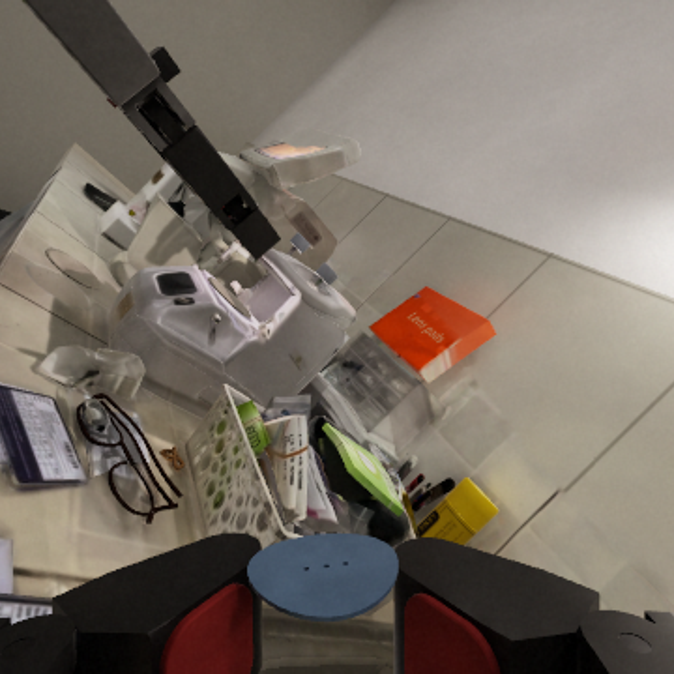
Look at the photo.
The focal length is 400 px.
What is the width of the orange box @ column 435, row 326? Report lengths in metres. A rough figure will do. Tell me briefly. 0.15 meters or so.
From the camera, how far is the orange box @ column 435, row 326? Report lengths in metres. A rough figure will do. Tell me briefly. I'd estimate 0.72 meters.
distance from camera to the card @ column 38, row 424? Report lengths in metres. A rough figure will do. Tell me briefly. About 0.29 meters.
